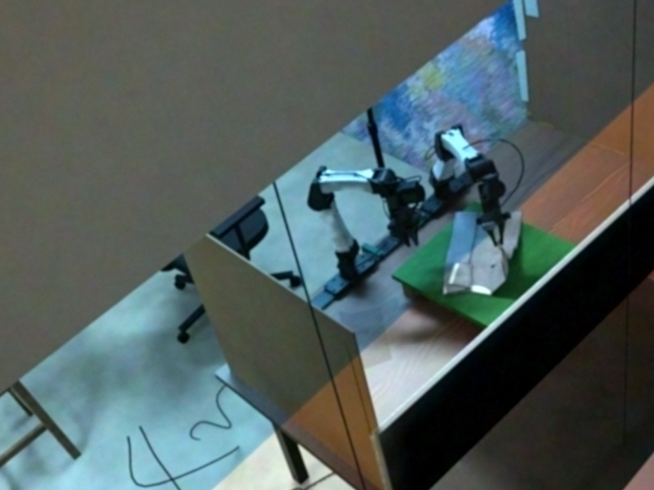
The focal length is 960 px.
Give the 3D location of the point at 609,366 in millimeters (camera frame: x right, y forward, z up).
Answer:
(1125, 3868, -484)

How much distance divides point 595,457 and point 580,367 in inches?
17.03

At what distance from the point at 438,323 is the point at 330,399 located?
686 mm

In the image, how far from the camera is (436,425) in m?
2.633

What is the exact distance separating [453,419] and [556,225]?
3.442 ft

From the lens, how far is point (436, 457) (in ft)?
8.883

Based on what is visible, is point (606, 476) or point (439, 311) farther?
point (606, 476)

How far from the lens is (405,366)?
3.099 meters

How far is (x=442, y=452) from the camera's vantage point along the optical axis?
107.14 inches

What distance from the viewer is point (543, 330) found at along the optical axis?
9.308 feet

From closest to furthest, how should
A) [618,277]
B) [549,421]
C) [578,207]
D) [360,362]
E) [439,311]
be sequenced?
1. [360,362]
2. [618,277]
3. [439,311]
4. [578,207]
5. [549,421]

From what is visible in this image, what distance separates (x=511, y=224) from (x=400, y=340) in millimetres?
569

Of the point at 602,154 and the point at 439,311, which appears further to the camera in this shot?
the point at 602,154

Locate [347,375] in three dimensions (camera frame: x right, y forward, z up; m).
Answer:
(0.051, 2.445, -0.333)

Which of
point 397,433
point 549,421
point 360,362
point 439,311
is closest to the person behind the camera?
point 360,362

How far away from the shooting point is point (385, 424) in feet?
8.101

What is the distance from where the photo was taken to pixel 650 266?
3169 mm

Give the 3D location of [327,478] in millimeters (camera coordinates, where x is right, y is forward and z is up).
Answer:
(1, 3724, -910)

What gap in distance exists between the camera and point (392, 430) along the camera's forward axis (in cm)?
248.6

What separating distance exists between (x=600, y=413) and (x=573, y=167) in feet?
3.104

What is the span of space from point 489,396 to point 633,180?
120.6 cm

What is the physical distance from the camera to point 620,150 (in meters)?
3.656
